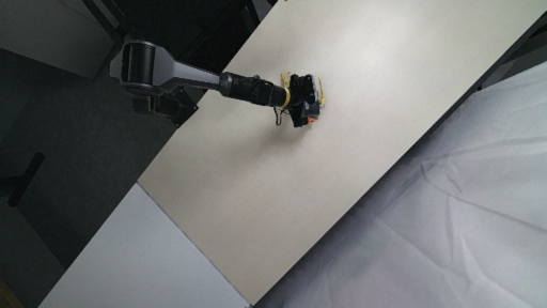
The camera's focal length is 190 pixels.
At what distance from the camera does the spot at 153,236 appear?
From the lens, the spot at 153,236 is about 31.8 inches away.
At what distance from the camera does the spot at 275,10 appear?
From the lens, the spot at 275,10 is about 28.3 inches away.
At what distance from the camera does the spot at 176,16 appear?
From the lens, the spot at 176,16 is about 32.3 inches away.
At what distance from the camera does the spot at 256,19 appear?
From the lens, the spot at 256,19 is about 43.3 inches away.
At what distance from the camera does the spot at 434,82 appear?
From the lens, the spot at 434,82 is about 24.6 inches away.
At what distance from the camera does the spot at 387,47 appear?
From the lens, the spot at 387,47 is about 25.6 inches away.
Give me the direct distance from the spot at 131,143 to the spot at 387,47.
The Euclidean distance from the spot at 131,143 to the spot at 387,47 measures 77.9 inches.
